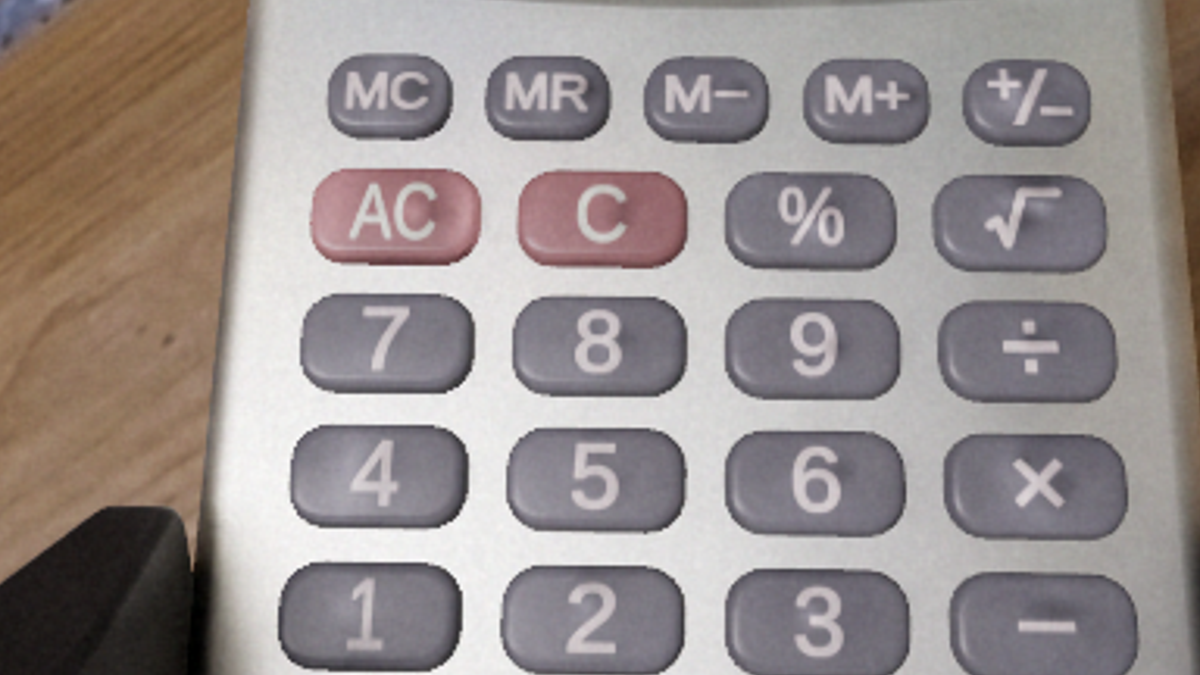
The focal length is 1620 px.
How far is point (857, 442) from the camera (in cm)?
9.0
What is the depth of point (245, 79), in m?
0.10
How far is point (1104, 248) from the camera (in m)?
0.09
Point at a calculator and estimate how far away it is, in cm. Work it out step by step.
Location: (829, 267)
Opposite edges: (225, 240), (1187, 240)
Apparent size = 1187 - 225 = 962 px
Actual size: about 5.6 cm
Depth = focal length * actual size / apparent size = 1620 * 5.6 / 962 = 9.4 cm
